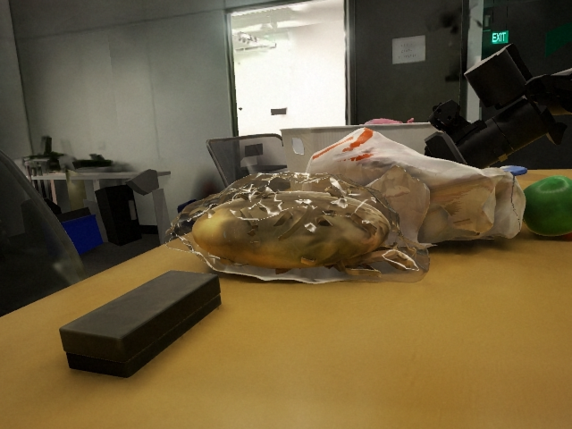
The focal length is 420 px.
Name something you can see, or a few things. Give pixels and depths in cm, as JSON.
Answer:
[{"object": "dark long block", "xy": [99, 340], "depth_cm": 26.4}, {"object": "crumpled clear bag", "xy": [292, 237], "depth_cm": 40.3}]

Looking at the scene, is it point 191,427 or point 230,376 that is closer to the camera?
point 191,427

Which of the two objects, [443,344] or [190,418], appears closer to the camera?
[190,418]

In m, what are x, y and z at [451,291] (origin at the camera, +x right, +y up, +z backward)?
(0.152, -0.071, -0.383)

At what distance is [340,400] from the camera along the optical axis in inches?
9.25

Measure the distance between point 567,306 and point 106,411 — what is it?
35.1 cm

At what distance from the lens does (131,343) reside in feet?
0.88

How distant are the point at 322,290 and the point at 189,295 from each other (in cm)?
13.1

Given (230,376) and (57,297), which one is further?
(57,297)

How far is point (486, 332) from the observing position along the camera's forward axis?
30.4cm

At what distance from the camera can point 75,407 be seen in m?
0.24

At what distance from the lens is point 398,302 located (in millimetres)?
365

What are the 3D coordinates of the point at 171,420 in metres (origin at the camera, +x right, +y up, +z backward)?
(-0.062, -0.111, -0.225)

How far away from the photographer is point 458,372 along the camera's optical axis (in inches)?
10.12

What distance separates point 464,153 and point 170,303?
0.46 meters

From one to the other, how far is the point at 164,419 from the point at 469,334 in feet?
0.70

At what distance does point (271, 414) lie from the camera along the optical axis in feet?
0.74

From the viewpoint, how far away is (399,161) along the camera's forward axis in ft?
1.62
